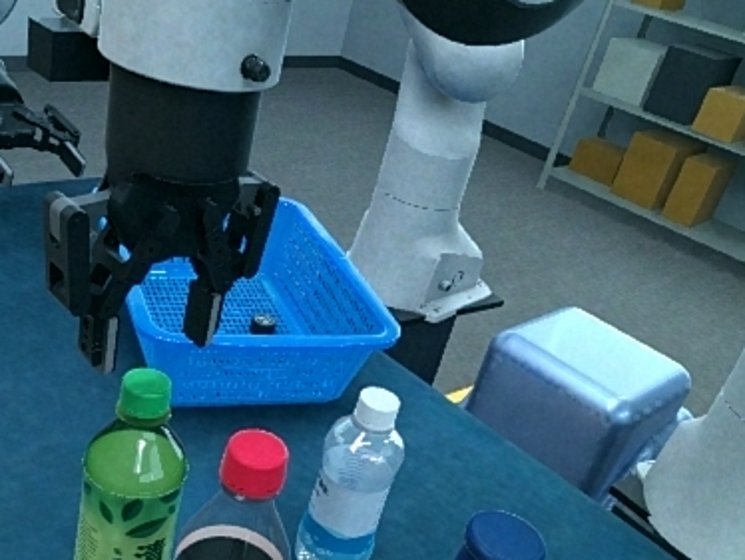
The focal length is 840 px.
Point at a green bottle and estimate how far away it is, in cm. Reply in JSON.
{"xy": [138, 473], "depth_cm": 51.3}
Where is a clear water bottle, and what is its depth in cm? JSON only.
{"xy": [345, 529], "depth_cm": 64.2}
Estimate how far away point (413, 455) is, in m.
0.846
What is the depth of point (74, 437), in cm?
76.4
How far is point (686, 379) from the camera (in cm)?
108.4
